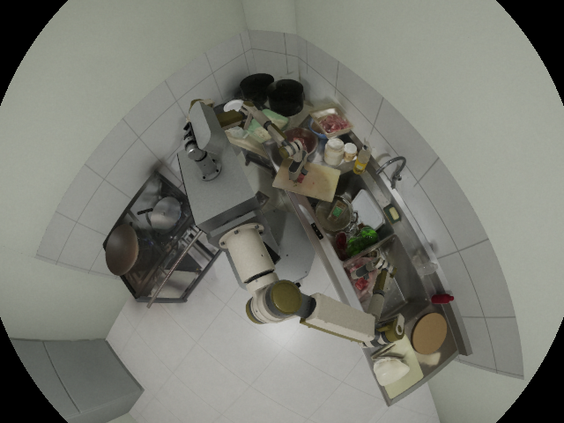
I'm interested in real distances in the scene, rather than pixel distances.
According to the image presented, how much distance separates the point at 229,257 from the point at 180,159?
1091 mm

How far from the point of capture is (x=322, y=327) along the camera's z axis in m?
0.43

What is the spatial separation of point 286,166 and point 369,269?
77.2 centimetres

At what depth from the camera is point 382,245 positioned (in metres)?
1.26

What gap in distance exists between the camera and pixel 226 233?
49.3 cm

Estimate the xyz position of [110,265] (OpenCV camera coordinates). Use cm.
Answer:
(-121.4, 38.4, 108.1)

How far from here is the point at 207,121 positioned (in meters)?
0.37

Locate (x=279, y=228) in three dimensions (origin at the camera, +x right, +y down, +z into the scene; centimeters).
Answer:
(-1.7, 13.1, 157.3)

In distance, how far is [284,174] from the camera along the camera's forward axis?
4.088 ft

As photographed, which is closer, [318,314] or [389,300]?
[318,314]

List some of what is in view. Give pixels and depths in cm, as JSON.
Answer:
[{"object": "large white jar", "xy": [330, 159], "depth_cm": 120.4}, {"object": "yellow oil bottle", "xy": [364, 160], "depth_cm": 107.3}, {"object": "round brown disc", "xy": [432, 336], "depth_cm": 78.6}, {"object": "cutting board", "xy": [405, 349], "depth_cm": 79.9}, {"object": "white rectangular plastic lid", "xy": [370, 216], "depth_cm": 124.7}]

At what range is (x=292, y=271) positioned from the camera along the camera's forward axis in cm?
144.1

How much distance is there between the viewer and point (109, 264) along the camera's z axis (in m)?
1.08

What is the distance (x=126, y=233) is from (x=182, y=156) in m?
1.09

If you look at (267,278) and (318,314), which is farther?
(267,278)

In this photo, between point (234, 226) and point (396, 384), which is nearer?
point (234, 226)

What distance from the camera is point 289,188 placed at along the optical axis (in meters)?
1.21

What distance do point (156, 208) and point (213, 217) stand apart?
104.5 centimetres
